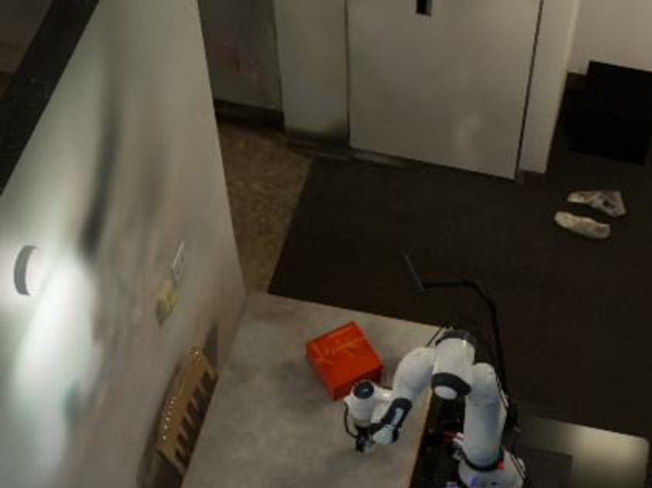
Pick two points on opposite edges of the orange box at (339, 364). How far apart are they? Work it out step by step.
Physical span ≈ 21.5 cm
Edges: (317, 375), (372, 349)
Span in pixels = √((372 - 317)² + (375 - 349)²) = 61 px
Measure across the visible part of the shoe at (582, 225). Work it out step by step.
Physical span ≈ 25.7 cm
Edges: (554, 218), (610, 232)
Span in pixels = √((610 - 554)² + (232 - 218)²) = 58 px
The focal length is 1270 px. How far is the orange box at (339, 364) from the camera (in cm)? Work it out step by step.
Distance from the camera = focal length · physical span / span in pixels = 1270 · 21.5 / 61 = 447.6 cm
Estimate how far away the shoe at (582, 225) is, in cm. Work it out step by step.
Distance from the camera = focal length · physical span / span in pixels = 1270 · 25.7 / 58 = 562.7 cm
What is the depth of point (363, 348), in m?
4.508
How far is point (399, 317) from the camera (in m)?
5.602
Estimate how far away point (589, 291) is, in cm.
568.6
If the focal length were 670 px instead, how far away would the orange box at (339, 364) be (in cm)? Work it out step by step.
Distance from the camera = focal length · physical span / span in pixels = 670 · 21.5 / 61 = 236.1 cm
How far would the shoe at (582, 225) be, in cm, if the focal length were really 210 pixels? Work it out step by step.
Distance from the camera = focal length · physical span / span in pixels = 210 · 25.7 / 58 = 93.1 cm
